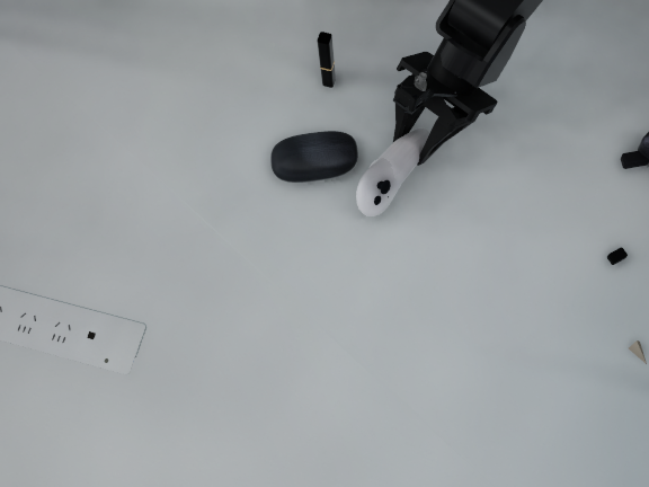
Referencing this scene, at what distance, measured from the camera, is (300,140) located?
119.5 centimetres

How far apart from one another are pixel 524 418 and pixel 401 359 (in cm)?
14.3

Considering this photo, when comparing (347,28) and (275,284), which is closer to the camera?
(275,284)

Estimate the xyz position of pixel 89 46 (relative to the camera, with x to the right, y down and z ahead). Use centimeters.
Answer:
(-29.5, -24.7, 128.8)

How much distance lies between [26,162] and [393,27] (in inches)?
18.74

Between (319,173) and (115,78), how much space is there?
0.293 metres

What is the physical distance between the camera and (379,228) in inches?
46.22

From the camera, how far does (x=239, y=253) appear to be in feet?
3.848

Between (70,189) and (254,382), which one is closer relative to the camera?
(254,382)

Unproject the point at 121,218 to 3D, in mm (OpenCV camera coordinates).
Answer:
(-237, -30, 1198)

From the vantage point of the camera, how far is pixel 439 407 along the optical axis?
1.094m

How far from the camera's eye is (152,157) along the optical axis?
122.5 cm

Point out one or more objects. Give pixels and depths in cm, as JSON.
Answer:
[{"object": "black computer mouse", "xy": [335, 147], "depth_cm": 118.7}, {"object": "black lipstick tube", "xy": [327, 49], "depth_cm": 116.4}, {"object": "white handheld controller", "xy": [393, 169], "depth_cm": 112.8}]

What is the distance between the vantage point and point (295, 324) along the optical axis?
113.8 cm

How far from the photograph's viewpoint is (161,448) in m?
1.095

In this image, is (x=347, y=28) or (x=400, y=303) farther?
(x=347, y=28)

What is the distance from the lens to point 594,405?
1086 millimetres

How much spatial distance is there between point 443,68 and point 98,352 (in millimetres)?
486
